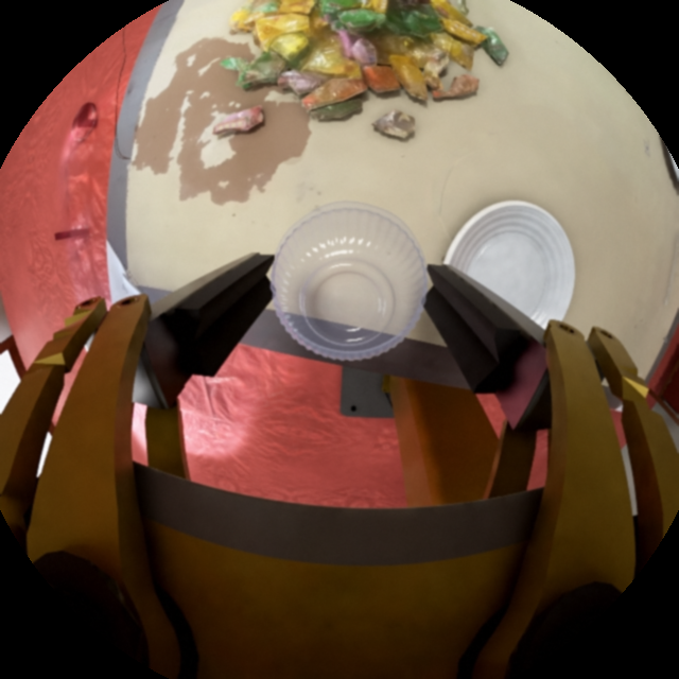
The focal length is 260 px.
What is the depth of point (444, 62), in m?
0.09
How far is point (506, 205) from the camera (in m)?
0.13
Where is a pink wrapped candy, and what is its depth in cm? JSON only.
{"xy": [365, 53], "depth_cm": 9.0}
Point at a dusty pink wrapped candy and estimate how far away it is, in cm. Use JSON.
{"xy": [466, 86], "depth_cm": 9.9}
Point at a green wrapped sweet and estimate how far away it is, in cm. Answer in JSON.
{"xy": [261, 71], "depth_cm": 9.7}
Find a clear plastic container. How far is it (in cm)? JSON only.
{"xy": [341, 274], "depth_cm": 9.8}
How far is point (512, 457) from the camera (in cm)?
4.6
